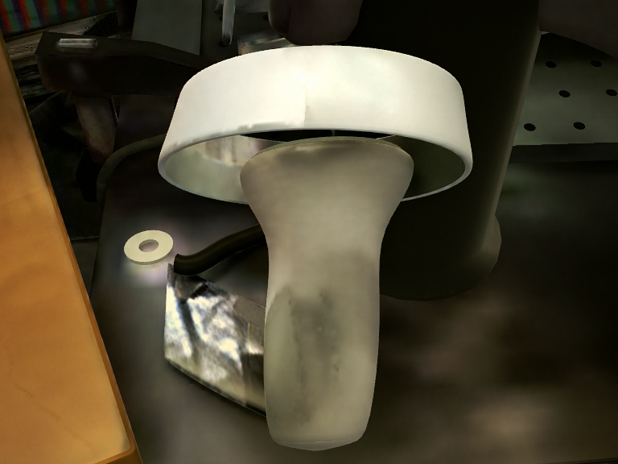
What depth does the camera see the spot at (127, 134) at? Round it.
roughly 0.39 m
Which lies at the greater depth: the controller at (322, 180) or the spot at (606, 373)?
the spot at (606, 373)
Is the spot at (94, 18) farther from the camera than the spot at (553, 317), or is it the other way around?
the spot at (94, 18)
For this image, determine the depth of the washer at (138, 254). Round it.
roughly 0.33 m
Please determine how far apart the controller at (322, 180) and the washer at (138, 254) are. Round it.
roughly 0.14 m
